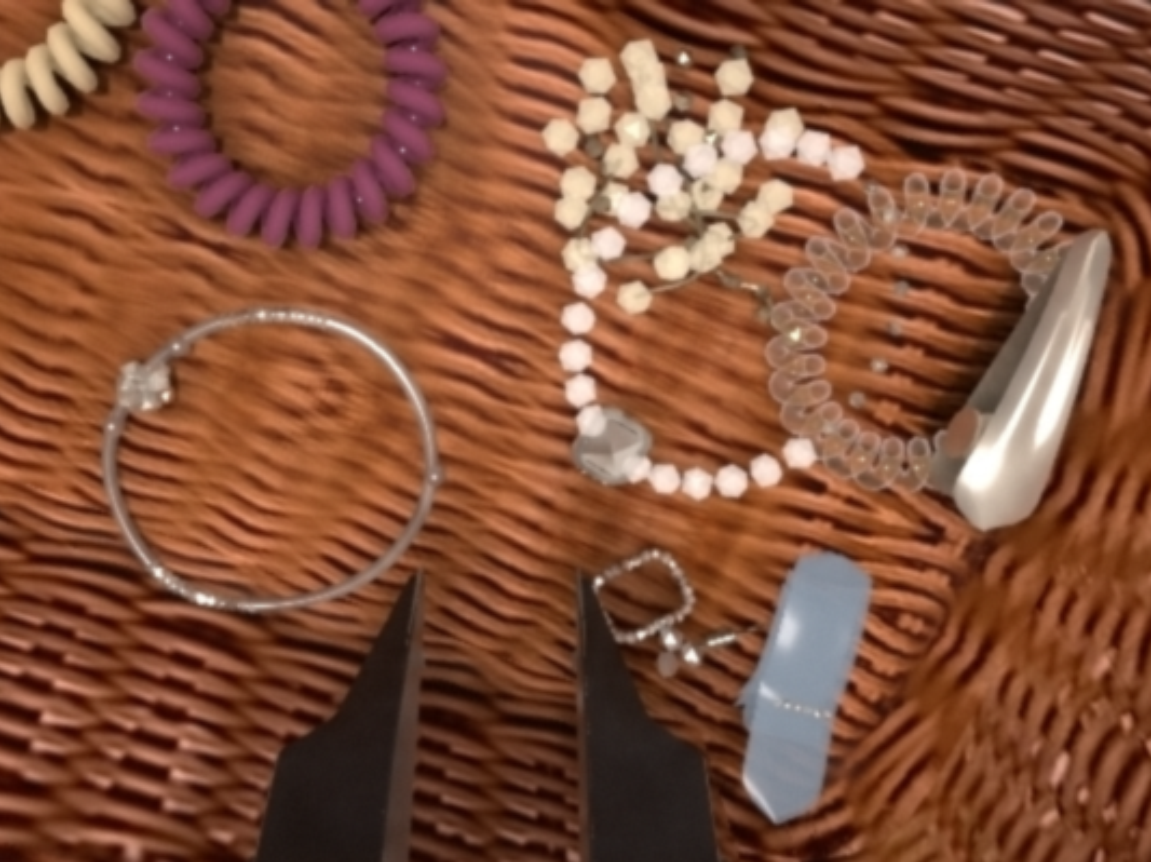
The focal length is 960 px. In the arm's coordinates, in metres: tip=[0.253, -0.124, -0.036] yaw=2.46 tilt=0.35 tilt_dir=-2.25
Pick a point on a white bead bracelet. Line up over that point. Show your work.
White bead bracelet: pixel (614, 459)
Where the gripper would land: (503, 471)
Offset right in the picture ≈ 0.019 m
Offset up in the picture ≈ 0.008 m
Picture right, in the arm's axes = (cos(yaw), sin(yaw)) = (cos(2.46), sin(2.46)) = (-0.777, 0.630)
Picture up, in the arm's axes = (-sin(yaw), cos(yaw)) = (-0.630, -0.777)
Move = offset right × picture right + offset up × picture up = 0.019 × (-0.777, 0.630) + 0.008 × (-0.630, -0.777) = (-0.020, 0.006) m
Target = tip + move = (0.253, -0.124) + (-0.020, 0.006) = (0.233, -0.118) m
Distance to move = √((-0.020)² + 0.006²) = 0.021 m
Lined up before the move (within 0.02 m)? 0.021 ≥ 0.02, so no
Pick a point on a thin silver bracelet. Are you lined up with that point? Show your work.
Thin silver bracelet: pixel (126, 389)
Where the gripper would land: (503, 471)
Offset right in the picture ≈ -0.066 m
Offset up in the picture ≈ 0.017 m
Picture right, in the arm's axes = (cos(yaw), sin(yaw)) = (cos(2.46), sin(2.46)) = (-0.777, 0.630)
Picture up, in the arm's axes = (-sin(yaw), cos(yaw)) = (-0.630, -0.777)
Move = offset right × picture right + offset up × picture up = -0.066 × (-0.777, 0.630) + 0.017 × (-0.630, -0.777) = (0.041, -0.055) m
Target = tip + move = (0.253, -0.124) + (0.041, -0.055) = (0.294, -0.179) m
Distance to move = √(0.041² + (-0.055)²) = 0.069 m
Lined up (within 0.02 m)? 0.069 ≥ 0.02, so no
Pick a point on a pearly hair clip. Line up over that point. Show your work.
Pearly hair clip: pixel (994, 454)
Where the gripper would land: (503, 471)
Offset right in the picture ≈ 0.078 m
Offset up in the picture ≈ 0.012 m
Picture right, in the arm's axes = (cos(yaw), sin(yaw)) = (cos(2.46), sin(2.46)) = (-0.777, 0.630)
Picture up, in the arm's axes = (-sin(yaw), cos(yaw)) = (-0.630, -0.777)
Move = offset right × picture right + offset up × picture up = 0.078 × (-0.777, 0.630) + 0.012 × (-0.630, -0.777) = (-0.068, 0.040) m
Target = tip + move = (0.253, -0.124) + (-0.068, 0.040) = (0.185, -0.084) m
Distance to move = √((-0.068)² + 0.040²) = 0.079 m
Lined up before the move (within 0.02 m)? 0.079 ≥ 0.02, so no
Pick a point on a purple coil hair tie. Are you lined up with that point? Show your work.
Purple coil hair tie: pixel (163, 65)
Where the gripper would land: (503, 471)
Offset right in the picture ≈ -0.052 m
Offset up in the picture ≈ 0.071 m
Picture right, in the arm's axes = (cos(yaw), sin(yaw)) = (cos(2.46), sin(2.46)) = (-0.777, 0.630)
Picture up, in the arm's axes = (-sin(yaw), cos(yaw)) = (-0.630, -0.777)
Move = offset right × picture right + offset up × picture up = -0.052 × (-0.777, 0.630) + 0.071 × (-0.630, -0.777) = (-0.004, -0.088) m
Target = tip + move = (0.253, -0.124) + (-0.004, -0.088) = (0.249, -0.212) m
Distance to move = √((-0.004)² + (-0.088)²) = 0.088 m
Lined up (within 0.02 m)? 0.088 ≥ 0.02, so no
